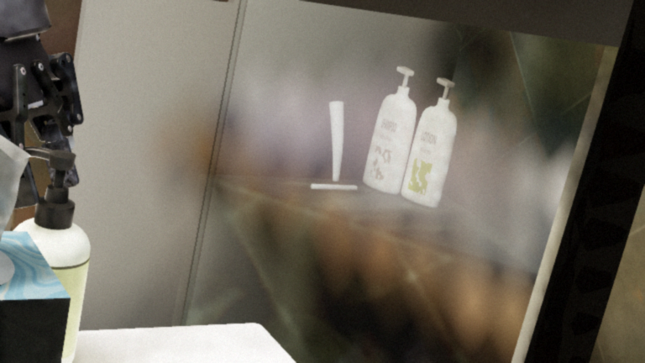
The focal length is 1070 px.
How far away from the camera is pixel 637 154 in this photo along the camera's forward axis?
80.6 cm

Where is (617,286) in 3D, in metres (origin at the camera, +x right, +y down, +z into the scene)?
(0.584, 0.208, 2.107)

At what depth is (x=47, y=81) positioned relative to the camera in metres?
0.81

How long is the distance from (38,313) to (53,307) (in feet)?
0.03

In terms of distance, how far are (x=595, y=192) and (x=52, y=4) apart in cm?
152.2

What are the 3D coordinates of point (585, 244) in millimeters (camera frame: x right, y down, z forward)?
(201, 48, 815)

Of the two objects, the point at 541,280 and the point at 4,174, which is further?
the point at 541,280

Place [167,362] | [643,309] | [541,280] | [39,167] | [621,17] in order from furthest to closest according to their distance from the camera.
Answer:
[39,167]
[643,309]
[167,362]
[541,280]
[621,17]

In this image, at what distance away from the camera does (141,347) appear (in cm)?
90.7

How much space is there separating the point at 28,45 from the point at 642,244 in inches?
59.76

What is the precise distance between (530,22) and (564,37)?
0.03m

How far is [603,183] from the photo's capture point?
80.0 centimetres

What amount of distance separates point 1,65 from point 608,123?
1.458 ft

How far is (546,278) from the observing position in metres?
0.81

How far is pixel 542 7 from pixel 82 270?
0.40 meters

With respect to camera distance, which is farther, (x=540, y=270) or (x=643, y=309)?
(x=643, y=309)

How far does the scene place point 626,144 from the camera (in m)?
0.80

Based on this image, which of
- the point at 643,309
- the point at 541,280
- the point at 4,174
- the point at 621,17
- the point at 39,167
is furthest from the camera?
the point at 39,167

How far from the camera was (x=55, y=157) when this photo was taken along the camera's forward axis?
0.80 metres

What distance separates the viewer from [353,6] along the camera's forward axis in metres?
0.65

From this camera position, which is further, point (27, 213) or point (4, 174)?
point (27, 213)

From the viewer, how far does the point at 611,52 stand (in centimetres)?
76.5

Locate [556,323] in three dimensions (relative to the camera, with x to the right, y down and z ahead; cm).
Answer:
(18.3, 11.1, 83.2)
